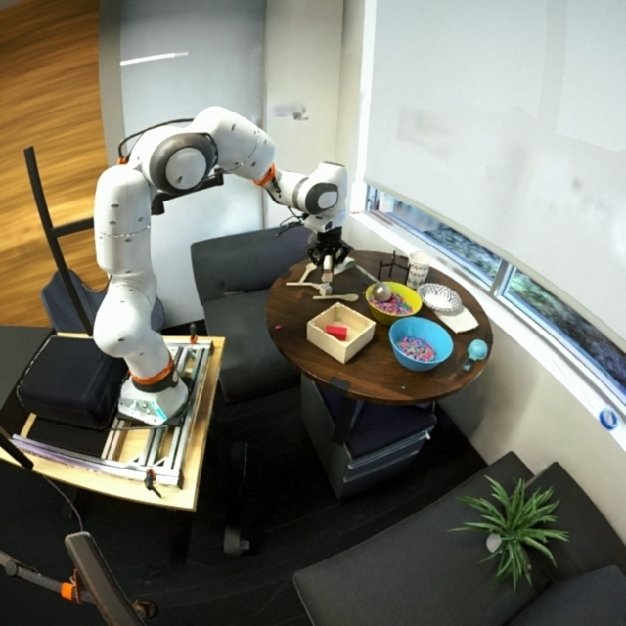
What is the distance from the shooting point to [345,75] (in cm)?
176.0

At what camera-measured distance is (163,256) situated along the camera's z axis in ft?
6.864

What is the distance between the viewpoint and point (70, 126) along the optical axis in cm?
127.2

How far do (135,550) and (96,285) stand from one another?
1.825m

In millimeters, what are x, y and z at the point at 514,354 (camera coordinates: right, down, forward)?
(910, 188, 1196)

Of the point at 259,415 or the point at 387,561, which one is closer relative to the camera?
the point at 387,561

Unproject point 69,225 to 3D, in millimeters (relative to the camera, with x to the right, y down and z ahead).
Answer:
(-767, -276, 744)

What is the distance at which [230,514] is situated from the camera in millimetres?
1226

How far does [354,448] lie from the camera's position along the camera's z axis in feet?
3.385

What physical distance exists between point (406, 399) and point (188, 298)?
83.00 inches

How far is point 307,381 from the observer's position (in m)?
1.437

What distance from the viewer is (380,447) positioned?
3.457 feet

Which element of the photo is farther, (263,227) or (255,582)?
(263,227)

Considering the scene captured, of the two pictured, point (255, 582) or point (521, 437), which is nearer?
point (255, 582)

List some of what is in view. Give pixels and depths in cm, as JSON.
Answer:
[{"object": "napkin", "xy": [456, 321], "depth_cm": 93.6}, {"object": "patterned paper plate", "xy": [433, 301], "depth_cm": 102.6}, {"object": "wooden box", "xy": [361, 329], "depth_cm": 87.8}, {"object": "blue bowl", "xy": [444, 344], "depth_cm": 79.7}, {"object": "potted plant", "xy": [516, 510], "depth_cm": 78.8}]

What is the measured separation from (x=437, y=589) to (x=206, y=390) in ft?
3.632

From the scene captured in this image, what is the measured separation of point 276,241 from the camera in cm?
208.8

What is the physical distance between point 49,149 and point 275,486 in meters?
2.466
